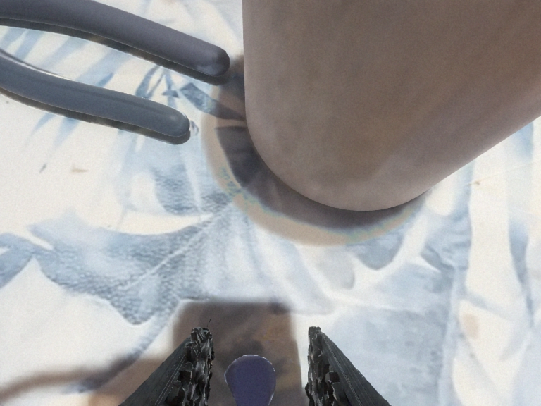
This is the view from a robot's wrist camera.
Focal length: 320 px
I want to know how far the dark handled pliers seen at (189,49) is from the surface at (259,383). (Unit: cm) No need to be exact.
14 cm.

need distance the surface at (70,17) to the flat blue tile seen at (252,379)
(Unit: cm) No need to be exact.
18 cm.

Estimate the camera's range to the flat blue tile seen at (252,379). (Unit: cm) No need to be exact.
11 cm.

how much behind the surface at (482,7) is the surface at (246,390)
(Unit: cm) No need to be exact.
7 cm.

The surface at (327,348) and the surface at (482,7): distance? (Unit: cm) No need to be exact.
7 cm.

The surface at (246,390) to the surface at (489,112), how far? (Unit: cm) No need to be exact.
11 cm.

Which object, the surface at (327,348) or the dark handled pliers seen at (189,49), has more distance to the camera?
The dark handled pliers seen at (189,49).

